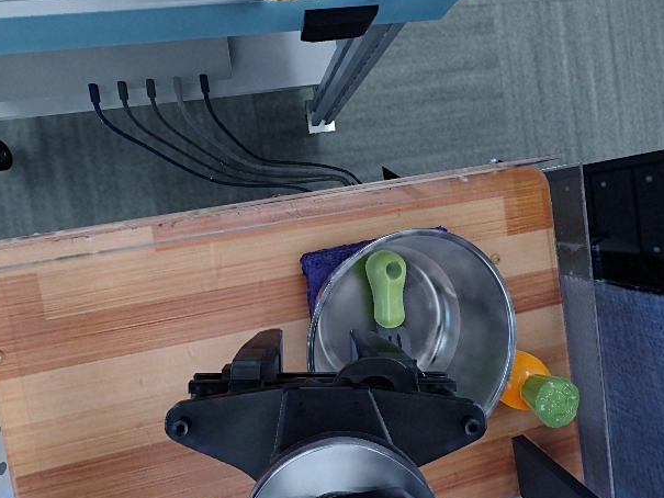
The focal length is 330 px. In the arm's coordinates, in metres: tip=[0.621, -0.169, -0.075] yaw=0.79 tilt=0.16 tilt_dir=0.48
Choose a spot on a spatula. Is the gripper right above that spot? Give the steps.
Spatula: at (390, 285)
Where the gripper would land: (311, 342)
Offset right in the image: about 0.047 m
Offset up in the image: about 0.029 m
Image right, in the arm's axes = (cos(yaw), sin(yaw)) = (cos(0.79), sin(0.79)) = (0.704, 0.710)
Image up, in the arm's axes = (-sin(yaw), cos(yaw)) = (-0.710, 0.704)
Move = offset right * image right + offset up * image up = 0.047 * (0.704, 0.710) + 0.029 * (-0.710, 0.704) = (0.012, 0.054) m
New position = tip + move = (0.621, -0.169) + (0.012, 0.054) = (0.633, -0.115) m
Distance to move = sqrt(0.012^2 + 0.054^2) = 0.055 m
Lined up (within 0.02 m)? 0.055 >= 0.02, so no
